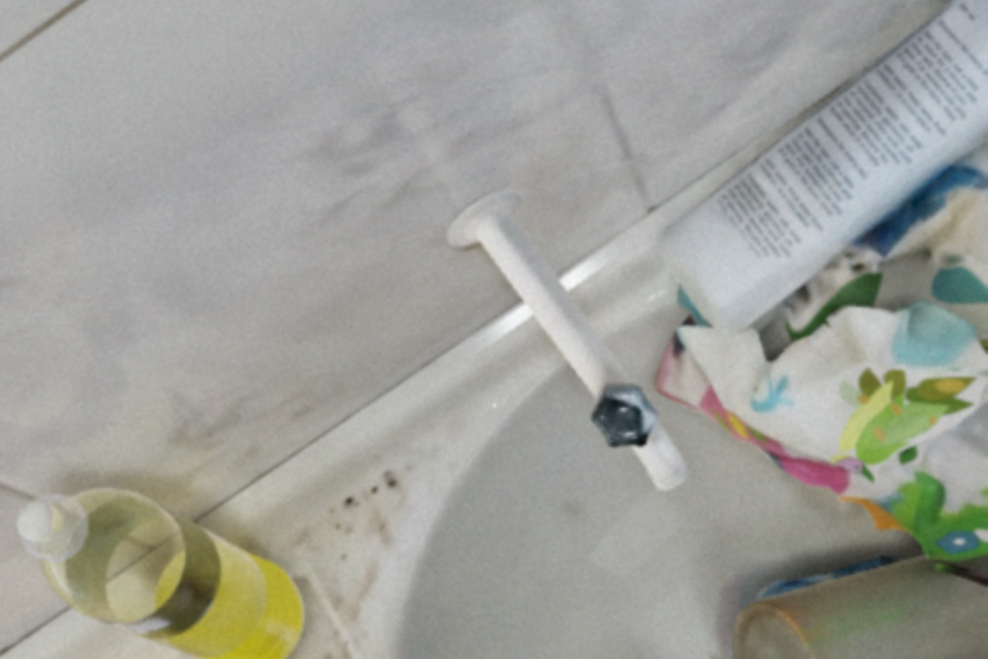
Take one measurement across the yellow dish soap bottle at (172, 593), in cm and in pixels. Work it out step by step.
Physical size ≈ 5.5 cm
Edges: (149, 640), (204, 529)
Apparent size = sqrt((204 - 149)^2 + (640 - 529)^2) = 124 px
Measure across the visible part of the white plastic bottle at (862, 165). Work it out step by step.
Physical size ≈ 6.0 cm
Edges: (817, 109), (897, 209)
Apparent size = sqrt((897 - 817)^2 + (209 - 109)^2) = 128 px
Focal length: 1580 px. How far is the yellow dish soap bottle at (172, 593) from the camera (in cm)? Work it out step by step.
Distance = focal length * physical size / apparent size = 1580 * 5.5 / 124 = 70.1 cm
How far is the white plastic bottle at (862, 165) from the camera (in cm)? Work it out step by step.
Distance = focal length * physical size / apparent size = 1580 * 6.0 / 128 = 74.1 cm
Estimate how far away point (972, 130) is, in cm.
72.2
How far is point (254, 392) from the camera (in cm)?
75.9
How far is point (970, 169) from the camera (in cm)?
73.2
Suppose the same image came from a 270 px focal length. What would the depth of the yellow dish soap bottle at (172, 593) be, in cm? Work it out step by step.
Distance = focal length * physical size / apparent size = 270 * 5.5 / 124 = 12.0 cm
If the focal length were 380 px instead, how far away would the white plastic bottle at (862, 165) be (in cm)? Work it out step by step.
Distance = focal length * physical size / apparent size = 380 * 6.0 / 128 = 17.8 cm
